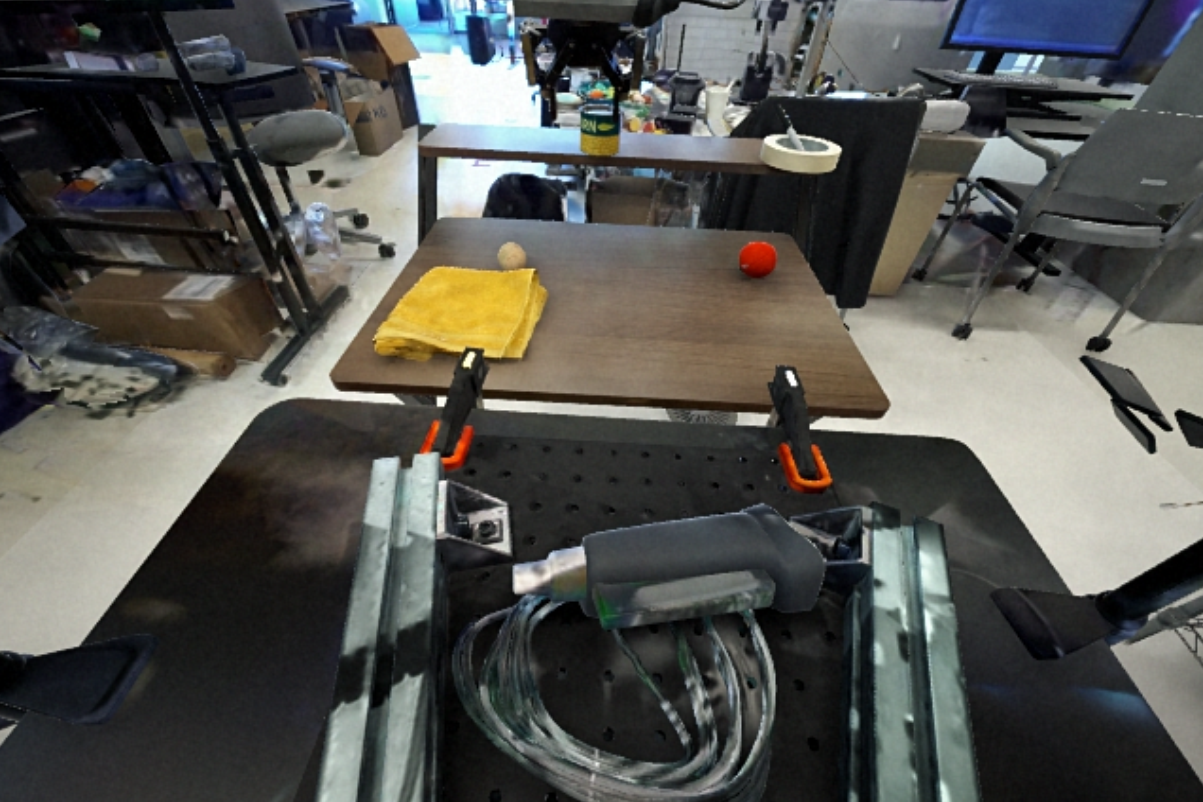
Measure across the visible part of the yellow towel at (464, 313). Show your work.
Physical size ≈ 18.1 cm
Edges: (391, 313), (540, 313)
Apparent size = 540 − 391 = 149 px
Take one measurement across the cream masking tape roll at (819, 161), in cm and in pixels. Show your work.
Physical size ≈ 10.8 cm
Edges: (762, 148), (837, 159)
Apparent size = √((837 − 762)² + (159 − 148)²) = 76 px
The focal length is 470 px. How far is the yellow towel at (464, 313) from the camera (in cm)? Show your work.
Distance from the camera = focal length × physical size ÷ apparent size = 470 × 18.1 ÷ 149 = 57.1 cm
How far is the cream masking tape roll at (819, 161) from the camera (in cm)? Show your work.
Distance from the camera = focal length × physical size ÷ apparent size = 470 × 10.8 ÷ 76 = 66.8 cm
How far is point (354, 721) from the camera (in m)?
0.192
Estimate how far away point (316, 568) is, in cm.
29.3
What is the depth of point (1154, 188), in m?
1.480
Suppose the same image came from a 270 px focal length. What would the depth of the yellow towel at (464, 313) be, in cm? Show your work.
Distance from the camera = focal length × physical size ÷ apparent size = 270 × 18.1 ÷ 149 = 32.8 cm
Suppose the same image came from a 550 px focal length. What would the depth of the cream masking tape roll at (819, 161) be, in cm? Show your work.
Distance from the camera = focal length × physical size ÷ apparent size = 550 × 10.8 ÷ 76 = 78.2 cm
